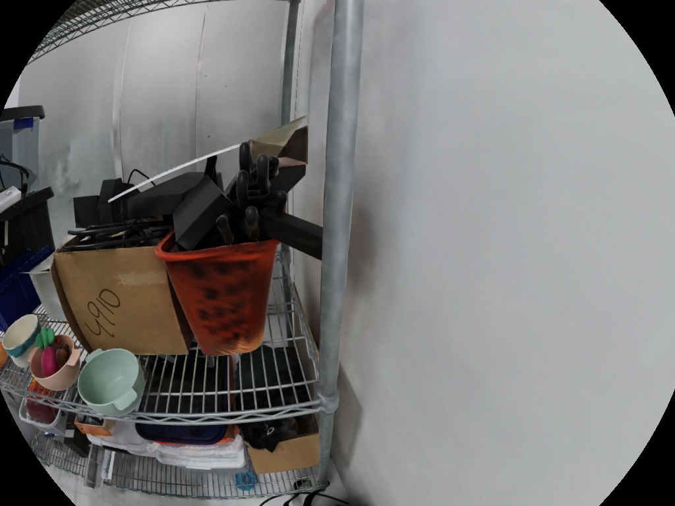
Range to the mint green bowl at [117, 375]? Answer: It's about 26.8cm away.
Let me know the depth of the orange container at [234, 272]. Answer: About 29.7cm.
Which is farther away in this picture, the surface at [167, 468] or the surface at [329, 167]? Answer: The surface at [167, 468], I'd say.
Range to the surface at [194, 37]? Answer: I'd estimate 76.5cm.
